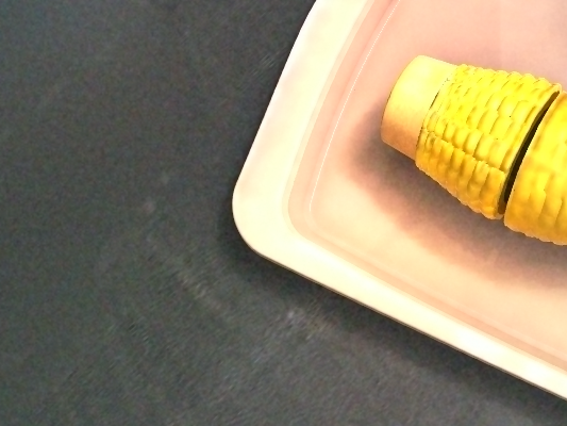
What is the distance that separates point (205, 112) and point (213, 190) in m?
0.03

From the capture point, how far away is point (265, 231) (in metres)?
0.28

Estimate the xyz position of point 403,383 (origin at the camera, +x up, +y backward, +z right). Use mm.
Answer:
(-45, -270, 32)

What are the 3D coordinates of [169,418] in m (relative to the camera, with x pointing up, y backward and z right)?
(-0.055, -0.274, -0.031)

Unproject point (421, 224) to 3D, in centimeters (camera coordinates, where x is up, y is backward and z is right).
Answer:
(-0.3, -28.2, 3.8)

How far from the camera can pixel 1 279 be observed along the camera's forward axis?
295mm

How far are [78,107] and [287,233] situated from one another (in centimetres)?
8.3

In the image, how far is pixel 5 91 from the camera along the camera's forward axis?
31.7cm

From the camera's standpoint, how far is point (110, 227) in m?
0.30

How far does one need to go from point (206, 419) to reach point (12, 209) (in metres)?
0.09

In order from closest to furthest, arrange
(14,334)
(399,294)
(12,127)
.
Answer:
(399,294)
(14,334)
(12,127)

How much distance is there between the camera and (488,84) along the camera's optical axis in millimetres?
257

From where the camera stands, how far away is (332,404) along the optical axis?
27.0 centimetres

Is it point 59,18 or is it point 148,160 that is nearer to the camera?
point 148,160

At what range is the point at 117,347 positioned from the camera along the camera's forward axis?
283 mm

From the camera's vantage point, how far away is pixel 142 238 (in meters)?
0.29

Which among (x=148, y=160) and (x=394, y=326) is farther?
(x=148, y=160)

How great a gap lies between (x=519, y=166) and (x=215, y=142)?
9.3 cm

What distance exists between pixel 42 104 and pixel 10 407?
0.304 feet

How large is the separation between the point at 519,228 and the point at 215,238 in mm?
86

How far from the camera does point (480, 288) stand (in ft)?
0.90

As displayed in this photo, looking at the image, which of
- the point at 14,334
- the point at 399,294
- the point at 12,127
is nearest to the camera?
the point at 399,294

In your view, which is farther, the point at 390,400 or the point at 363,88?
the point at 363,88
